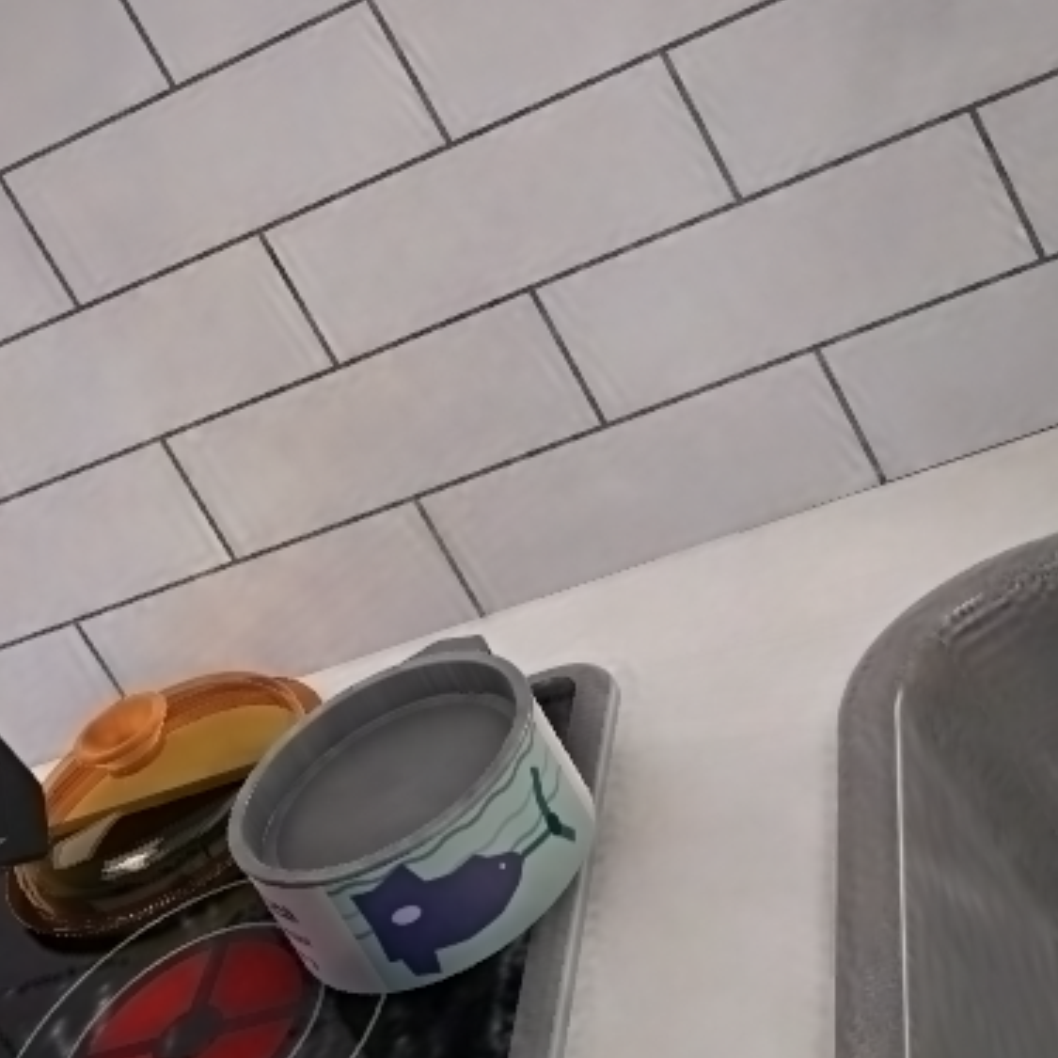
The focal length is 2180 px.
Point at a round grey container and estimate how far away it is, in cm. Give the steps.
Position in the image: (433, 774)
Opposite edges: (276, 916), (554, 731)
Span in pixels = sqrt((554 - 276)^2 + (916 - 731)^2) = 334 px
True span ≈ 6.3 cm
Depth = focal length * true span / span in pixels = 2180 * 6.3 / 334 = 41.1 cm
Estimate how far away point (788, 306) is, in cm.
46.4
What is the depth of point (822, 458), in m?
0.478
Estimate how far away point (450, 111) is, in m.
0.465
